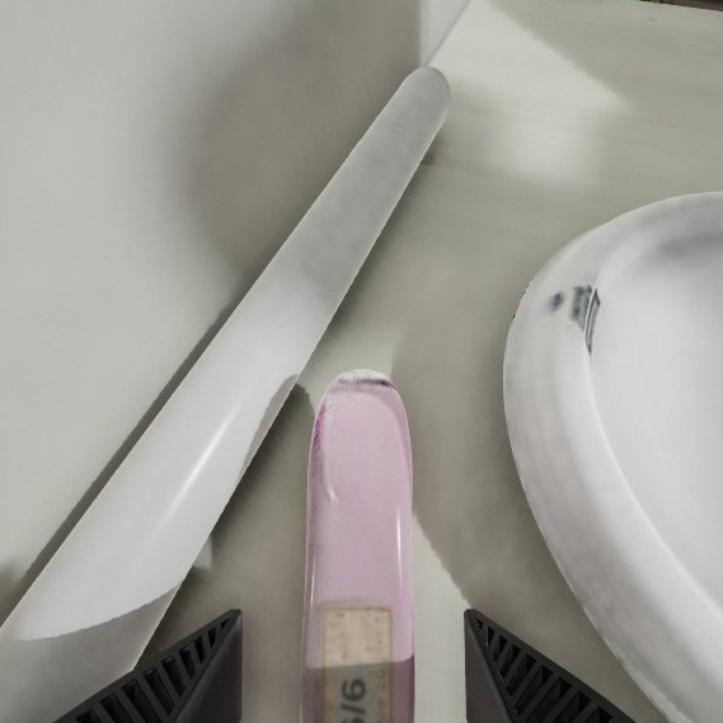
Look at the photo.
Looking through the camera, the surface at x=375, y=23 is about 7.9 inches away.
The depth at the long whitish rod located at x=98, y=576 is 3.3 inches.
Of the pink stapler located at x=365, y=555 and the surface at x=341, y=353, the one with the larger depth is the surface at x=341, y=353.
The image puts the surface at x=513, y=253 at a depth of 7.1 inches.
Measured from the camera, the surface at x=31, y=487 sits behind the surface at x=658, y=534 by 0.8 inches.
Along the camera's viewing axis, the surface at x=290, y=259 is 5.3 inches out.
